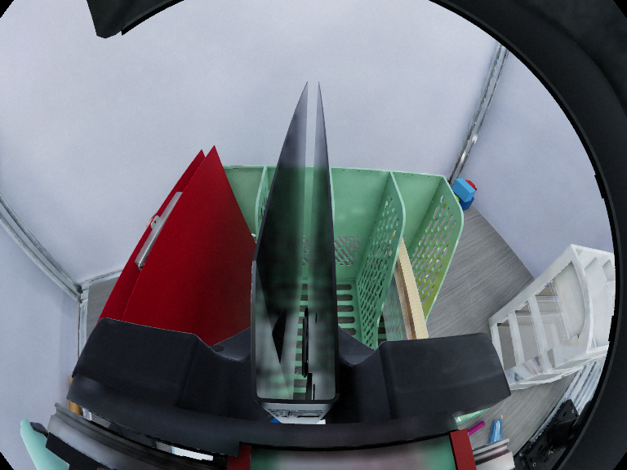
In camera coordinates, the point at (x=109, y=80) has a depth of 26.1 cm.
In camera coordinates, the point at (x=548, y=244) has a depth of 52.4 cm.
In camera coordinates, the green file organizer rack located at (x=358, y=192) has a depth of 35.2 cm.
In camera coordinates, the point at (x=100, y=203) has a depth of 39.4 cm.
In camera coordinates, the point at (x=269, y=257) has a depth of 8.6 cm.
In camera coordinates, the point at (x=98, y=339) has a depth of 3.1 cm.
